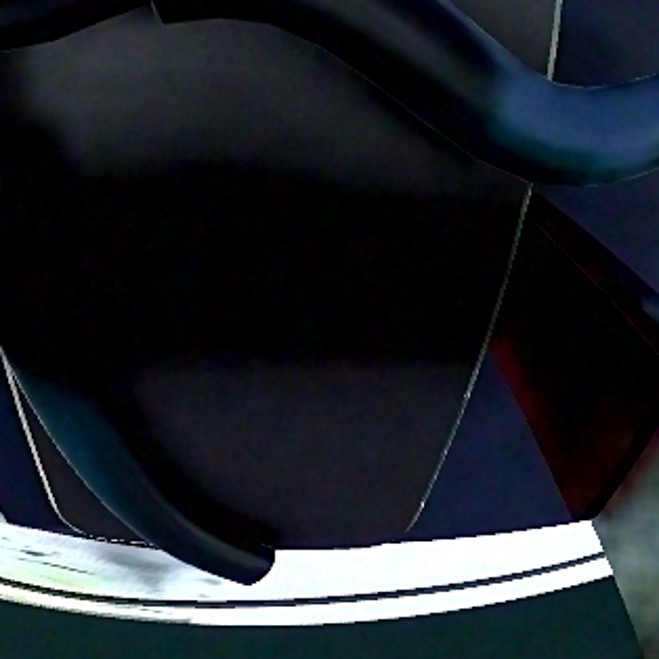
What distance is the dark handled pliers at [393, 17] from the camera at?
4.6cm
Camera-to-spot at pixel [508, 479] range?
18.2cm
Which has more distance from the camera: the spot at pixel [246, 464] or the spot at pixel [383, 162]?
the spot at pixel [246, 464]
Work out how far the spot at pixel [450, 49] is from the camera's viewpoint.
4.8cm
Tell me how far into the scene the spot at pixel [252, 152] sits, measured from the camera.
6.0cm
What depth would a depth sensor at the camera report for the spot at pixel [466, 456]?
17.0cm
